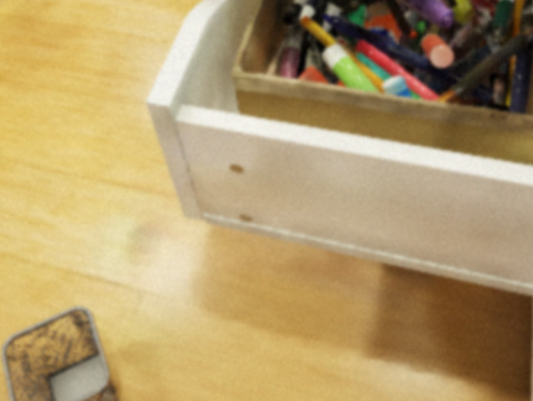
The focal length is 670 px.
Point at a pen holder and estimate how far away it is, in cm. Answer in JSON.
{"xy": [93, 387], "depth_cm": 76.4}
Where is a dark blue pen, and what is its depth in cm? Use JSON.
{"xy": [408, 56], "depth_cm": 48.8}
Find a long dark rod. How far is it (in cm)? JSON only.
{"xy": [483, 72], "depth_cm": 46.4}
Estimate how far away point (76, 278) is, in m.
0.854
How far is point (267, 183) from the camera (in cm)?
43.6
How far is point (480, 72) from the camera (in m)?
0.463
